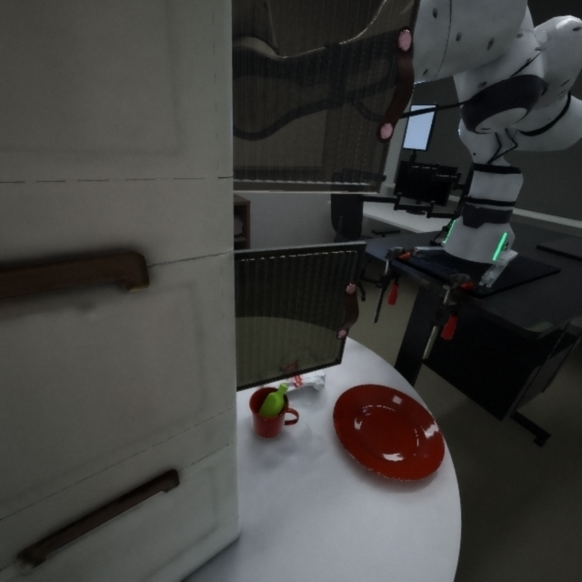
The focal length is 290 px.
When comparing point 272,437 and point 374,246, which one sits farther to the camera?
point 374,246

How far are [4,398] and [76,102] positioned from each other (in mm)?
208

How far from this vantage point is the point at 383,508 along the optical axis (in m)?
0.576

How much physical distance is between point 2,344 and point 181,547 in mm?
412

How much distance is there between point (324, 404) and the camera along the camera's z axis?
31.16 inches

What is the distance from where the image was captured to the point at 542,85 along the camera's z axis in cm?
44.4

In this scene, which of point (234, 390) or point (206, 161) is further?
point (234, 390)

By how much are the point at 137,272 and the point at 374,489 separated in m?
0.645

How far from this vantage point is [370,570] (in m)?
0.492

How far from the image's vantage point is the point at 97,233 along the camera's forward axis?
0.199 metres

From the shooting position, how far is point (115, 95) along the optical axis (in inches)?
6.95

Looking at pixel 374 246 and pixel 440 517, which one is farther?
pixel 374 246

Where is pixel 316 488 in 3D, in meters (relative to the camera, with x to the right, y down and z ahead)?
(0.051, 0.405, 0.599)

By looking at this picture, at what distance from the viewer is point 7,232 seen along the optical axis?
0.172 meters

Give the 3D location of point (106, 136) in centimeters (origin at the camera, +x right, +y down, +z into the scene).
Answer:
(-11.5, -9.6, 18.2)

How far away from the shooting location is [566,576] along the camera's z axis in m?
1.085

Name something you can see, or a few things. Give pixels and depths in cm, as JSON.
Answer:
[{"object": "red mug", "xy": [270, 430], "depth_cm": 66.9}]

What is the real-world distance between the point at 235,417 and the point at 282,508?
1.062ft
